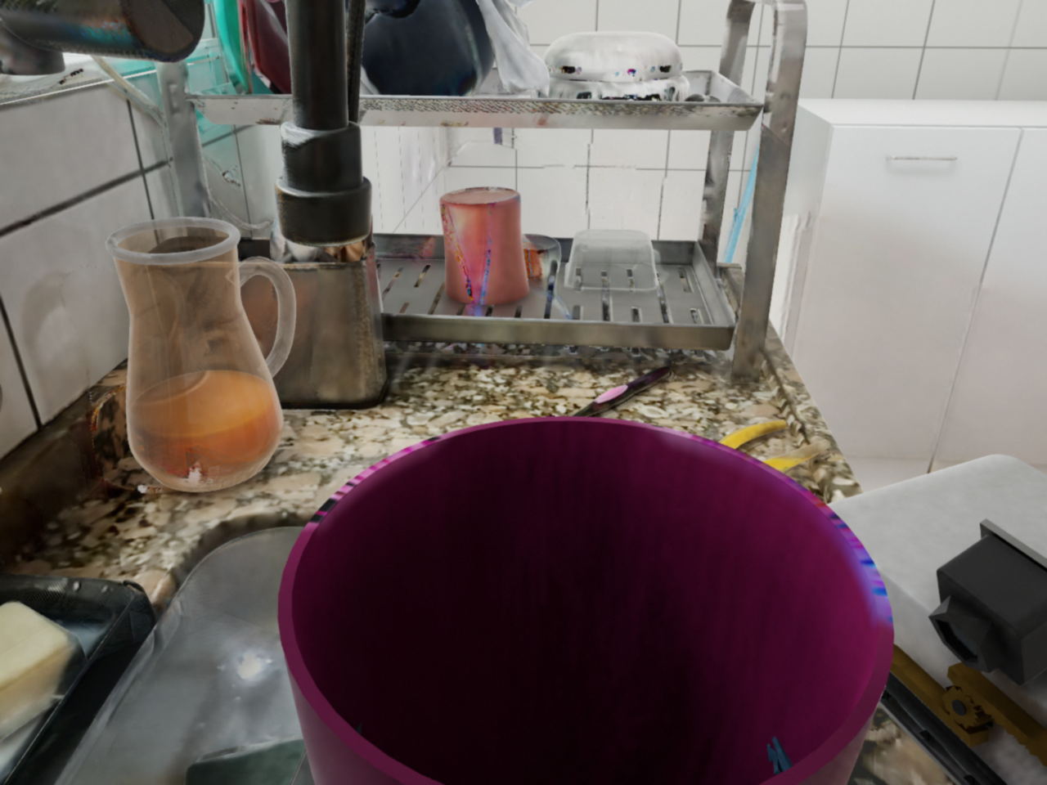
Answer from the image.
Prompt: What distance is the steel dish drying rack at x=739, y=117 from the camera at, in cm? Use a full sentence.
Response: The range from the camera to the steel dish drying rack at x=739, y=117 is 64 centimeters.

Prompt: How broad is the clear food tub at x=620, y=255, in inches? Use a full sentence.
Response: Width-wise, the clear food tub at x=620, y=255 comes in at 4 inches.

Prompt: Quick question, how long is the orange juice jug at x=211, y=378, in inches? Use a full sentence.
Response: End to end, the orange juice jug at x=211, y=378 spans about 7 inches.

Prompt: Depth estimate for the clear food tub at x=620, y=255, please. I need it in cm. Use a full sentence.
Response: The clear food tub at x=620, y=255 has a depth from the camera of 85 centimeters.

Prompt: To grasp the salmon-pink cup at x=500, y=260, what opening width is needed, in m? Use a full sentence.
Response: The real width of the salmon-pink cup at x=500, y=260 is roughly 0.08 meters.

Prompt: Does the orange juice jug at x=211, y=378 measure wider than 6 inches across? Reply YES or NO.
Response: NO

